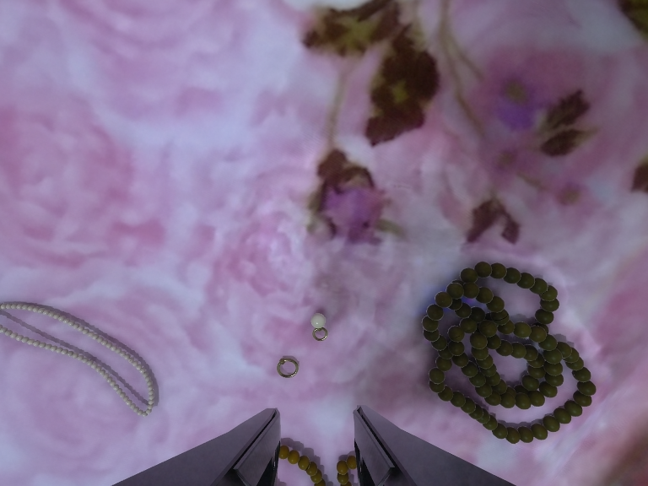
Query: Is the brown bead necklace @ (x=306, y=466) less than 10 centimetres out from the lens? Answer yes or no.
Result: no
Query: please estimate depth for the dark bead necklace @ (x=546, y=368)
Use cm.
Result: 17.5 centimetres
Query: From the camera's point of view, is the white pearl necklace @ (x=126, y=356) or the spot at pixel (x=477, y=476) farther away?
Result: the white pearl necklace @ (x=126, y=356)
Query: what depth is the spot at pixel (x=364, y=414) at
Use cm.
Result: 10.4 centimetres
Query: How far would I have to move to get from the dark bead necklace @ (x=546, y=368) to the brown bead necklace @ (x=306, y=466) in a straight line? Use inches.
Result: 5.8 inches
